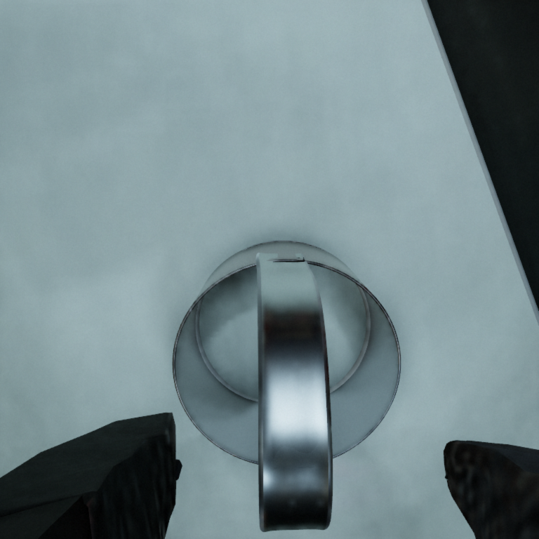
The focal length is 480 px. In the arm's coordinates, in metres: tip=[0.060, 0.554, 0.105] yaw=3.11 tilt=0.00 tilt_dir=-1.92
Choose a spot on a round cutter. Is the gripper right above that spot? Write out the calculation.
Round cutter: at (342, 415)
Spot straight below the gripper: (289, 315)
Offset right in the picture ≈ 0.015 m
Offset up in the picture ≈ -0.025 m
Picture right, in the arm's axes = (cos(yaw), sin(yaw)) = (cos(3.11), sin(3.11)) = (-1.000, 0.032)
Picture up, in the arm's axes = (-sin(yaw), cos(yaw)) = (-0.032, -1.000)
Move = offset right × picture right + offset up × picture up = 0.015 × (-1.000, 0.032) + (-0.025) × (-0.032, -1.000) = (-0.014, 0.025) m
Goal = tip + move = (0.060, 0.554) + (-0.014, 0.025) = (0.046, 0.579) m
Distance to move = √((-0.014)² + 0.025²) = 0.029 m
Lined up (within 0.02 m)? 0.029 ≥ 0.02, so no
